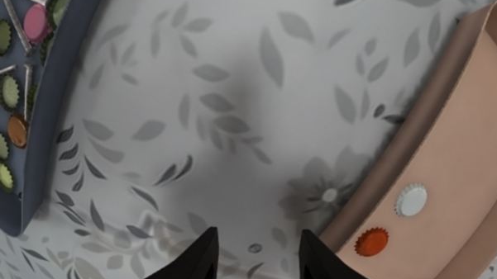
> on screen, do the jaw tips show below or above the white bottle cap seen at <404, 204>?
below
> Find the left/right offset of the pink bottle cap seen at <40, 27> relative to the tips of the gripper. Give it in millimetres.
left 155mm
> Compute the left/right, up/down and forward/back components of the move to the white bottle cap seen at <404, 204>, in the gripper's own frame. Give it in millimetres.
right 111mm, down 42mm, forward 70mm
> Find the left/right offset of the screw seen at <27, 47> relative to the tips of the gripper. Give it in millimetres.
left 169mm
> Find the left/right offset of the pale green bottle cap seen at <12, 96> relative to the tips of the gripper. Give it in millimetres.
left 200mm
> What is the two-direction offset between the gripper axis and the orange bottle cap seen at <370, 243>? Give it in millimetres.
right 87mm, down 76mm
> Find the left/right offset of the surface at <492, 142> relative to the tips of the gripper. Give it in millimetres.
right 207mm
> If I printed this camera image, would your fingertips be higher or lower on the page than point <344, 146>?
lower
